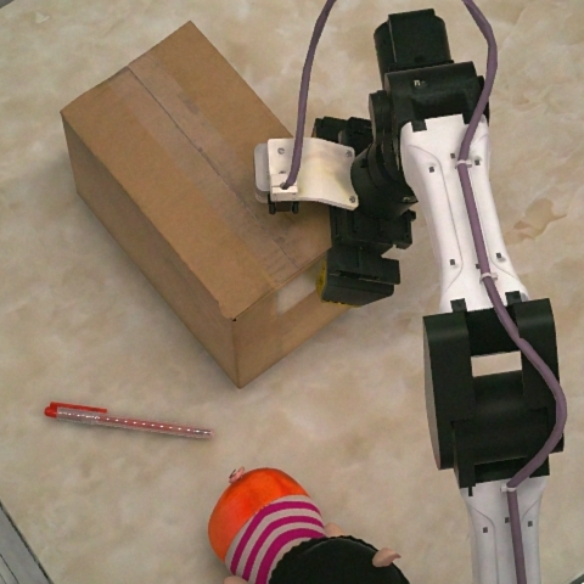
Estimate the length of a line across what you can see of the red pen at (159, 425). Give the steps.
Physical span ≈ 9.8 cm
Opposite edges: (97, 418), (214, 433)
Span in pixels = √((214 − 97)² + (433 − 418)²) = 118 px
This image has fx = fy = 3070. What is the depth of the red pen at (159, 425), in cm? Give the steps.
Depth = focal length × physical span / span in pixels = 3070 × 9.8 / 118 = 255.0 cm
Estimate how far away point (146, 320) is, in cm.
257.8
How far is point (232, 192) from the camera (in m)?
2.440
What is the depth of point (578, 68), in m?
2.657
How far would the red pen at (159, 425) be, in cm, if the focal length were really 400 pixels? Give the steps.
Depth = focal length × physical span / span in pixels = 400 × 9.8 / 118 = 33.2 cm
